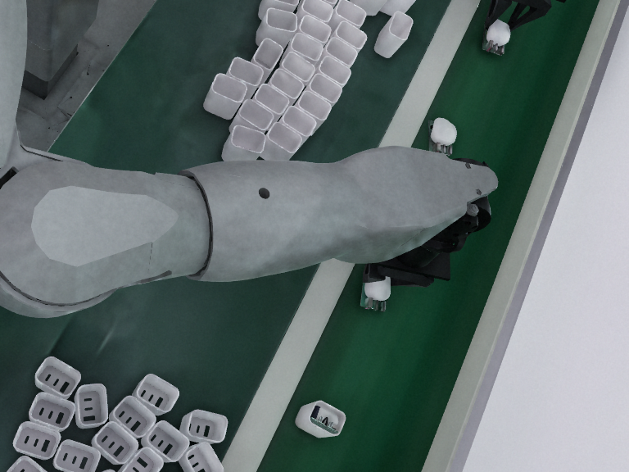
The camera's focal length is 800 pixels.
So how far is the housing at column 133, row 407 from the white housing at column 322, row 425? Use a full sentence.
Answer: The housing at column 133, row 407 and the white housing at column 322, row 425 sit about 216 mm from each other.
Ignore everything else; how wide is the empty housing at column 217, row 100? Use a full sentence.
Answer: The real-world width of the empty housing at column 217, row 100 is close to 42 mm.
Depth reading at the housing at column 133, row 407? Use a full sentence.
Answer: The camera is separated from the housing at column 133, row 407 by 899 mm.
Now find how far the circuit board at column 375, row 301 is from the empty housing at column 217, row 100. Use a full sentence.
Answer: A string stretched from the empty housing at column 217, row 100 to the circuit board at column 375, row 301 would measure 323 mm.
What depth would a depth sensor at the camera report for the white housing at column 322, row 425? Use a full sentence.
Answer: The depth at the white housing at column 322, row 425 is 927 mm.
